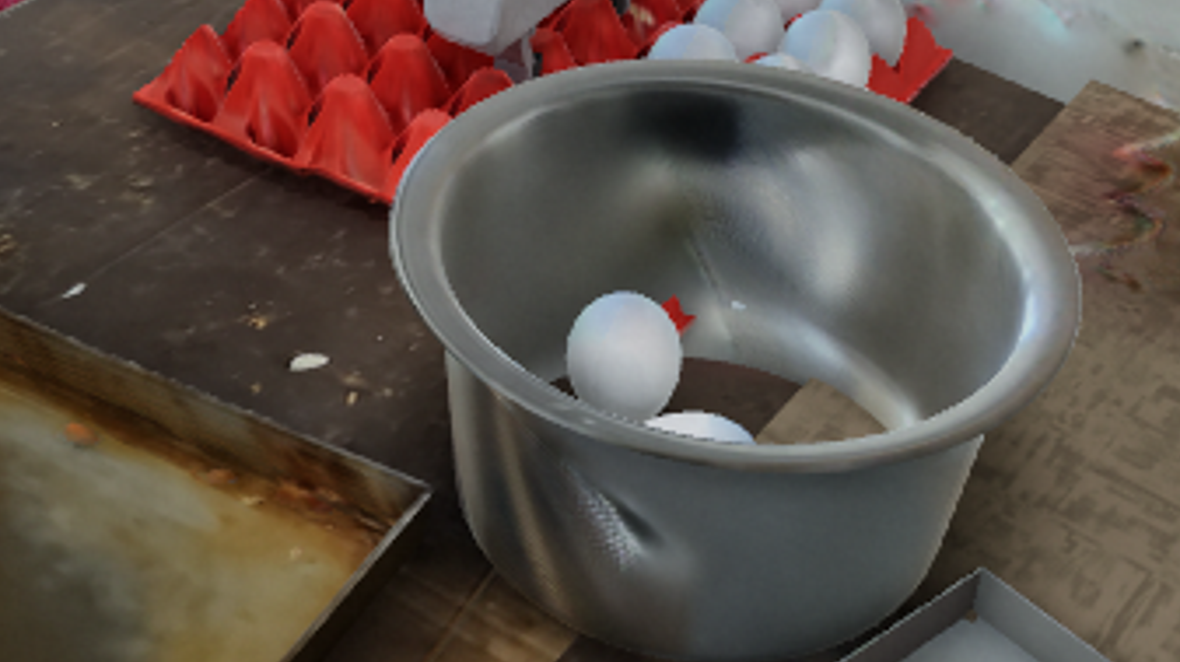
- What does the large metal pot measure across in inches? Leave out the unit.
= 9.2
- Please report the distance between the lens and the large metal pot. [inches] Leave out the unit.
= 35.9
